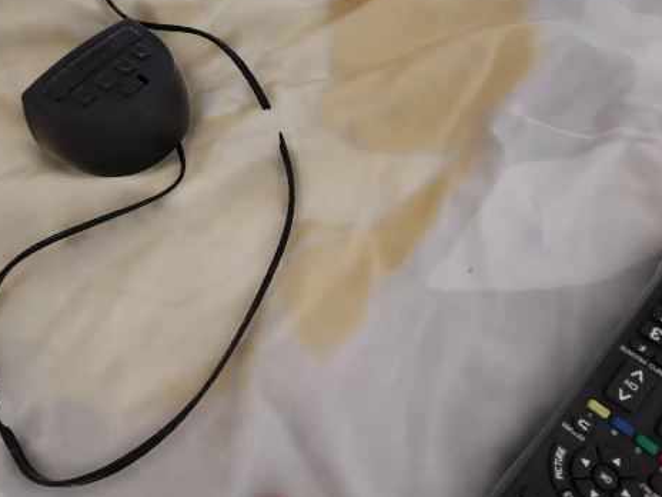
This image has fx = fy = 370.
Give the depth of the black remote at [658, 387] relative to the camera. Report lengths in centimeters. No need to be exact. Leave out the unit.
19
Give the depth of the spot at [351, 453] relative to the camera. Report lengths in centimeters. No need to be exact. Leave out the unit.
17
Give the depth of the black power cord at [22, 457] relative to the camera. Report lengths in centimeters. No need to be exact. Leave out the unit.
13
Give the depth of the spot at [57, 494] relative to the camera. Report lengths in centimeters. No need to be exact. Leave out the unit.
13
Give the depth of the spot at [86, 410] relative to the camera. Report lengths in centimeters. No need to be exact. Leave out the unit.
16
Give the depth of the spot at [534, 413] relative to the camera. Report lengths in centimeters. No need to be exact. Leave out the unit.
20
